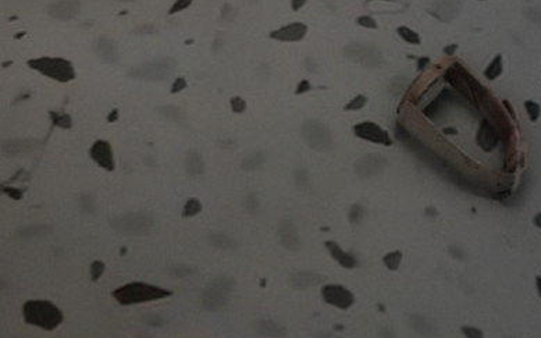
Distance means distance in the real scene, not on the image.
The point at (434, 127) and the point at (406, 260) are 6.5 cm apart.
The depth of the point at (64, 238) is 64.7 cm.
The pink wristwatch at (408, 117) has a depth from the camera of 67.6 cm.
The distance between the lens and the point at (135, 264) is 64.1 cm.
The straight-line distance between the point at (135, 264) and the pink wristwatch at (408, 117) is 14.9 cm.
